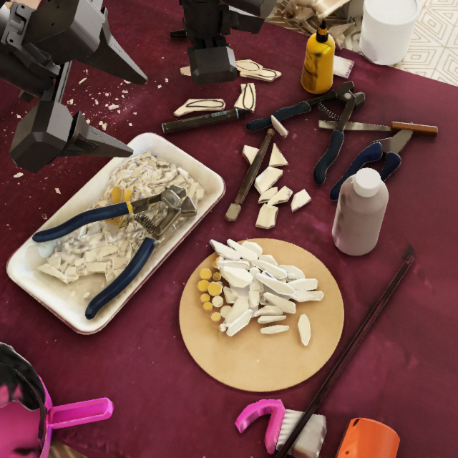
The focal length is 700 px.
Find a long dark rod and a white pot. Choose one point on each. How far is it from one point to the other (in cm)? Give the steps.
Long dark rod: at (385, 297), depth: about 88.8 cm
White pot: at (384, 18), depth: about 102.4 cm
Gap across the image: about 39.8 cm
Depth gap = 102.4 - 88.8 = 13.6 cm
Straight-line distance = sqrt(gap across the image^2 + depth gap^2) = sqrt(39.8^2 + 13.6^2) = 42.1 cm
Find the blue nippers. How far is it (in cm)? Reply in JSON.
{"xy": [147, 245], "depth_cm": 88.6}
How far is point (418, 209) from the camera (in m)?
0.97
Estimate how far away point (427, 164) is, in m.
1.01
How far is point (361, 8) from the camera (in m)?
1.14
